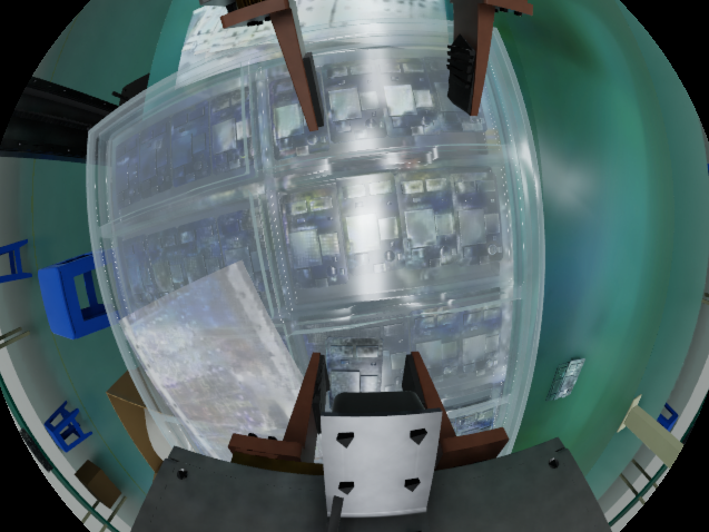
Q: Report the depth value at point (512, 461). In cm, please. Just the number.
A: 5.7
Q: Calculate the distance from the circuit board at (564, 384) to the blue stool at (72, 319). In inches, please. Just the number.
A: 52.8
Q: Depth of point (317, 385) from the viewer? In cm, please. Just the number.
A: 11.1
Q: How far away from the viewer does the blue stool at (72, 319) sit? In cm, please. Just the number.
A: 52.3
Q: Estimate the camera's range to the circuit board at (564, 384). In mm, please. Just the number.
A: 236
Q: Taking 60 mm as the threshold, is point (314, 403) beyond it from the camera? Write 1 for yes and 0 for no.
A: 1
